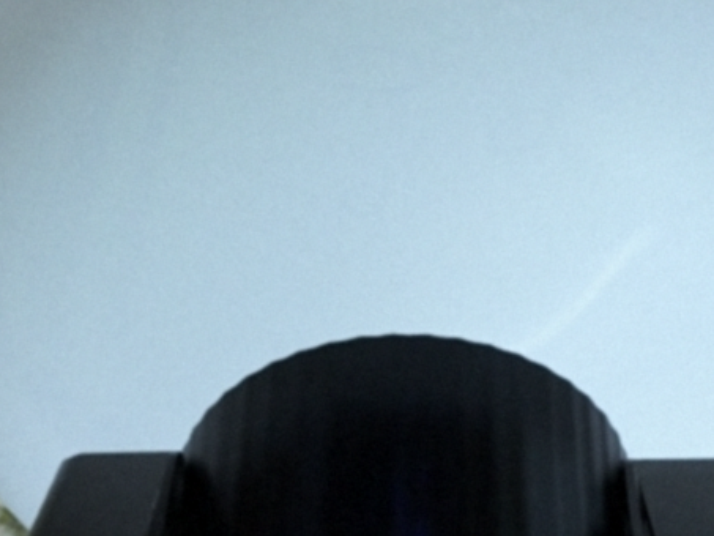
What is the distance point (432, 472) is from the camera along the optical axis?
0.080 m

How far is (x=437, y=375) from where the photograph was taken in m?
0.085

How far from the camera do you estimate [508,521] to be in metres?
0.079

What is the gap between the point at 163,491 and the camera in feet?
0.277

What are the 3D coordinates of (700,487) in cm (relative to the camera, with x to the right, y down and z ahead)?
(1.8, 1.2, 8.5)

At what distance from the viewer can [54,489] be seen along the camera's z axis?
86mm

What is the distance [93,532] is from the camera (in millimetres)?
80

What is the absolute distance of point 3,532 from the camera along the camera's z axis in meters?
0.519

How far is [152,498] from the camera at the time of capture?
0.084 metres

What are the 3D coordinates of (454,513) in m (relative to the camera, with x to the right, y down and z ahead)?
(0.005, 0.012, 0.078)

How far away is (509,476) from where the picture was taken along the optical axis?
0.081m
